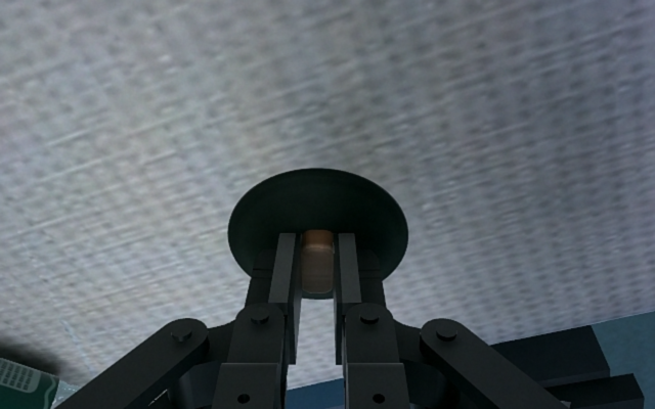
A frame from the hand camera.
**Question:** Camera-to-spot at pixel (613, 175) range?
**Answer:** ~276 millimetres

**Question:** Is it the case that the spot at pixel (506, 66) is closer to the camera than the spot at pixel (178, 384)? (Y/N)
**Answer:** N

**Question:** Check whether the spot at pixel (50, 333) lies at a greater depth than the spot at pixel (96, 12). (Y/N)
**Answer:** Y

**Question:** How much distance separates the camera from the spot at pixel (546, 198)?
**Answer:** ~286 millimetres

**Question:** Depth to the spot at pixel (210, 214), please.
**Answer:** ~290 millimetres

